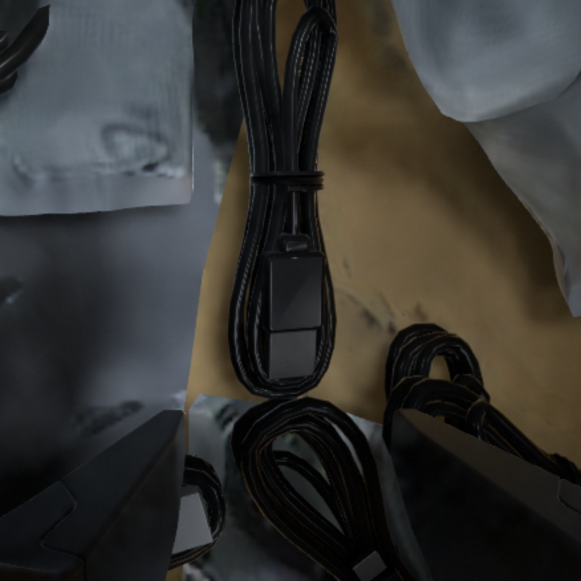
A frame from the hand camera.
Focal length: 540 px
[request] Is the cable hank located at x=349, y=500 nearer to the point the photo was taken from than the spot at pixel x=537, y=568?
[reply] No.
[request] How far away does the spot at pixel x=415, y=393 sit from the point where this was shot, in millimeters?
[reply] About 122 millimeters.
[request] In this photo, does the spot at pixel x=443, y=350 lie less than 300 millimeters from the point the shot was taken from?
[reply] Yes.
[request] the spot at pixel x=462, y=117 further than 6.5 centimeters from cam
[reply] Yes.
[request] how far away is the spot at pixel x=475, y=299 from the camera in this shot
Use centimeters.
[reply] About 15.4 centimeters.
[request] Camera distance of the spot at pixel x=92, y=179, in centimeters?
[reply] About 11.2 centimeters.
